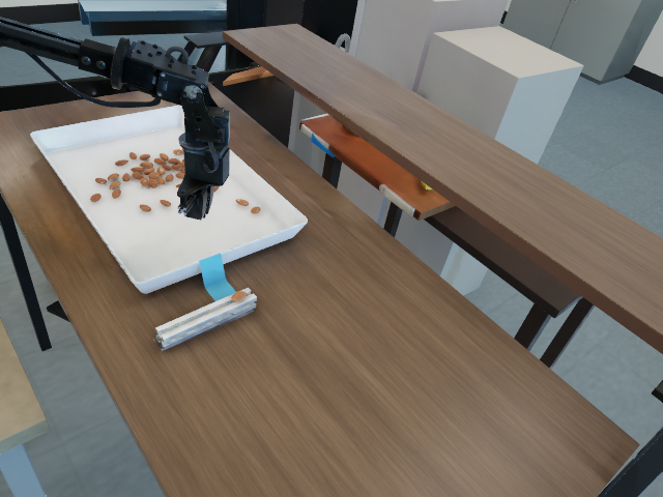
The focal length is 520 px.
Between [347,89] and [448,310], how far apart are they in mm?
457

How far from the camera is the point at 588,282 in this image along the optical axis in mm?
617

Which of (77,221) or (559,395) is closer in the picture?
(559,395)

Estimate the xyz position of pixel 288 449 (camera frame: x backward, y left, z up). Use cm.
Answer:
(-51.6, 4.2, -19.8)

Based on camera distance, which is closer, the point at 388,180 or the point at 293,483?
the point at 293,483

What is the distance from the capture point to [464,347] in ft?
2.144

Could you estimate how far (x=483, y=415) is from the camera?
0.581 meters

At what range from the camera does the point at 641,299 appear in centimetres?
60.7

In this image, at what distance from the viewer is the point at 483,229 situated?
0.999 m

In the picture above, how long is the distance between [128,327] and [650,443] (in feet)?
1.854

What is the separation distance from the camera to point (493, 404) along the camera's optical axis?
0.595 meters

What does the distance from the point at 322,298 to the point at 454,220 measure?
1.405 feet

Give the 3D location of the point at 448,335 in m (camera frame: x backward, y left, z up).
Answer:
(-0.664, -0.147, -0.111)

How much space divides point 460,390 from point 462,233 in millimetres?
433

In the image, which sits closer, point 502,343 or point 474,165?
point 502,343

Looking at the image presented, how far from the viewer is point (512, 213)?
706 millimetres

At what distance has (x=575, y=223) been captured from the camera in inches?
28.03
